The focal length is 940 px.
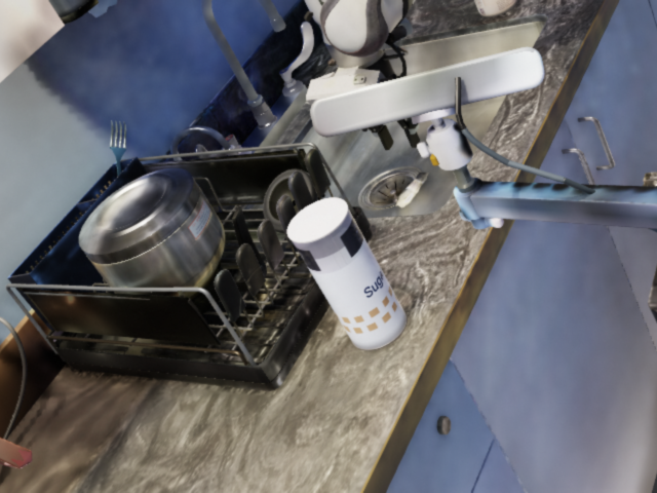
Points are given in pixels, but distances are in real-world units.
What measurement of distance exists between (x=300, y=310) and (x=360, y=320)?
0.109m

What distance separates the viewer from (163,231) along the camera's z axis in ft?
3.658

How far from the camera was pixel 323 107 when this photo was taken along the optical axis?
708 mm

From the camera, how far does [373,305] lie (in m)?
1.086

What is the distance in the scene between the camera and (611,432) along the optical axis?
1.517 m

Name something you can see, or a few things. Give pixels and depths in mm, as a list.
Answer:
- white scrap [413, 190]: 1629 mm
- fork [118, 151]: 1437 mm
- white sugar canister [320, 229]: 1035 mm
- gooseneck faucet spout [208, 16]: 1566 mm

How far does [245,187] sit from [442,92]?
2.301 ft

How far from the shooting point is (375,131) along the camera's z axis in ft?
5.142

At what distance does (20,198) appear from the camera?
135.9cm

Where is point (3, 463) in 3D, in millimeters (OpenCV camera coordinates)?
(-234, 156, 673)

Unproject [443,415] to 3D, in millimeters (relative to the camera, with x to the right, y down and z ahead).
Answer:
(138, 202, 1123)

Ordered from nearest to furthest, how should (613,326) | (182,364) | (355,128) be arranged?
(355,128) → (182,364) → (613,326)

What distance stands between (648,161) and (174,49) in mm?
871

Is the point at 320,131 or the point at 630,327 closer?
the point at 320,131

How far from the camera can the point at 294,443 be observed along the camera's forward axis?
1.060 m

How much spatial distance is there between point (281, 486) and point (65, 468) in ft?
1.147

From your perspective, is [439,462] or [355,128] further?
[439,462]

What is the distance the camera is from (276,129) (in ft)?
5.501
